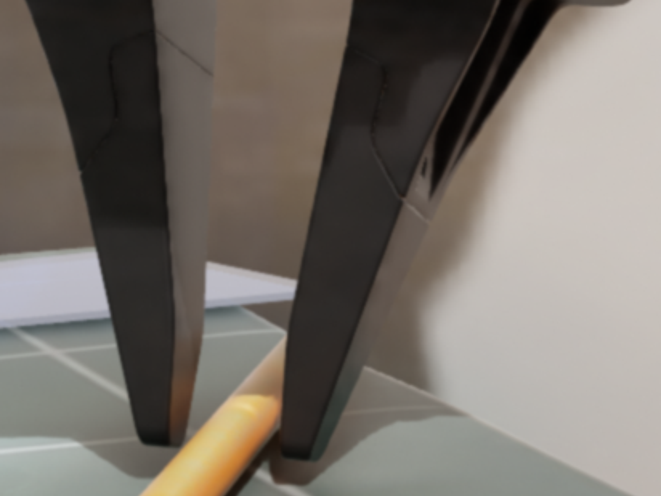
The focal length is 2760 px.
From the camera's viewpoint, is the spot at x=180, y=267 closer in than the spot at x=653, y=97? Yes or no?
Yes

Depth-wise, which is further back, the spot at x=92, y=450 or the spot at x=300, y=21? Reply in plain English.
The spot at x=300, y=21 is further.

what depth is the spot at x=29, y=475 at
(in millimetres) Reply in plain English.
Roughly 349 mm from the viewpoint.

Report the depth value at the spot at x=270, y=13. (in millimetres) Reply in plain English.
It's about 569 mm away.

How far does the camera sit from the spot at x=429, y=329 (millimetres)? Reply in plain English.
Approximately 594 mm.

